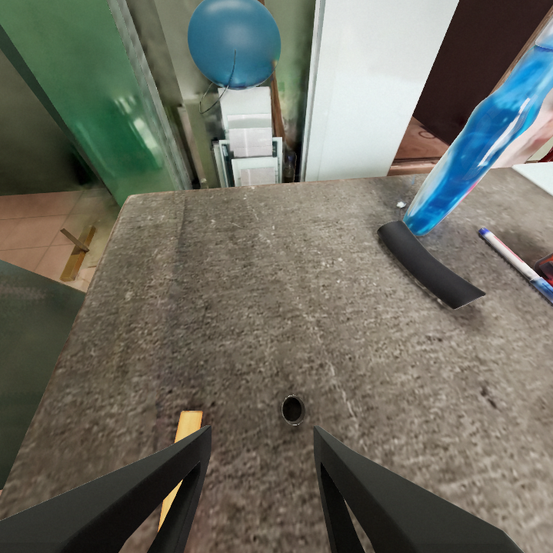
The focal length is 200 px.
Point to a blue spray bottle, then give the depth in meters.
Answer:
(478, 156), 0.207 meters

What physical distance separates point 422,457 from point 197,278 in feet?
0.911

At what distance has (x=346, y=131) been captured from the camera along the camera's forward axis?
101.7 cm

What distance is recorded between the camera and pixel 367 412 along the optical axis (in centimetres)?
18.4

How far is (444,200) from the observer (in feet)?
0.800

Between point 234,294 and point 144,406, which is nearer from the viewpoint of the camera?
point 144,406

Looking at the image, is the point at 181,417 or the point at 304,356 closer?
the point at 181,417

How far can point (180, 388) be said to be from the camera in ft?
0.621

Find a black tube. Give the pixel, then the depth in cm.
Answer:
[398,231], 26.6 cm

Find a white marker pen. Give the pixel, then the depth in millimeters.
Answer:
(504, 249), 280 millimeters

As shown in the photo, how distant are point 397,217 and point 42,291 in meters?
1.117

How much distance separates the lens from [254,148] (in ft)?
3.645

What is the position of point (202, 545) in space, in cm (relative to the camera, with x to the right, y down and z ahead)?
(-5.1, 18.4, 14.1)

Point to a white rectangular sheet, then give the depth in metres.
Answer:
[542,173], 0.393 metres

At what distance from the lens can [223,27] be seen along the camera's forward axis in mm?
741

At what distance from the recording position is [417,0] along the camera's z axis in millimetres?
724

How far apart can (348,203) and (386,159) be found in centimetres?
112.6

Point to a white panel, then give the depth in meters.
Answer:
(318,6), 0.748 meters

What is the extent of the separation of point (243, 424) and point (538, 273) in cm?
40.4

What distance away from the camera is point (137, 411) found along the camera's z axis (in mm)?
179

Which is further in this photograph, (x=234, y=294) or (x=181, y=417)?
(x=234, y=294)

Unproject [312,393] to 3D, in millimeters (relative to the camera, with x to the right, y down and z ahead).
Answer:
(34, 109, 190)
